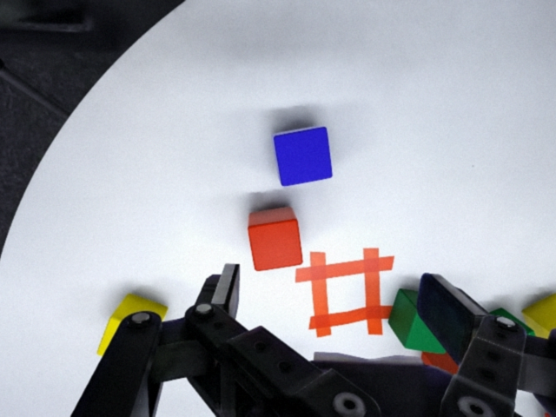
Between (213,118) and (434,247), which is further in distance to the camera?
(434,247)

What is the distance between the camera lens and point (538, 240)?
0.40m

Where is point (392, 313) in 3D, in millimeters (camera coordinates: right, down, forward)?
(140, 129, 406)

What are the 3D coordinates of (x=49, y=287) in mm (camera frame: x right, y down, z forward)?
(-261, 91, 373)

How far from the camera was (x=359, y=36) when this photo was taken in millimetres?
331

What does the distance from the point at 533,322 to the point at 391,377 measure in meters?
0.44

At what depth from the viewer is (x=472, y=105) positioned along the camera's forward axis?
35.6 centimetres

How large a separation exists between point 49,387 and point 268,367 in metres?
0.47

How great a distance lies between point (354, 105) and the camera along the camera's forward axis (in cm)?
34.7

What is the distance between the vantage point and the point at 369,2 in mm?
324

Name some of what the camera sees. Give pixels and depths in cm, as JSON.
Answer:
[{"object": "red cube", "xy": [281, 235], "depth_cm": 32.4}, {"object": "blue cube", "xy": [307, 158], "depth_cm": 30.7}]

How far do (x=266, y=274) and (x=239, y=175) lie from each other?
12.1 centimetres

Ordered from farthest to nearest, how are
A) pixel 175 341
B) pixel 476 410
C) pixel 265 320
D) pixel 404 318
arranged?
pixel 265 320 → pixel 404 318 → pixel 175 341 → pixel 476 410

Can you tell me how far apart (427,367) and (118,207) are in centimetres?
34.5

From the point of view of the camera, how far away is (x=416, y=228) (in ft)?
1.27

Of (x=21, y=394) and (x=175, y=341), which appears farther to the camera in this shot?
(x=21, y=394)

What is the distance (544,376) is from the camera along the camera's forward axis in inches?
4.13

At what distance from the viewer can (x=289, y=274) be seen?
39.0 centimetres
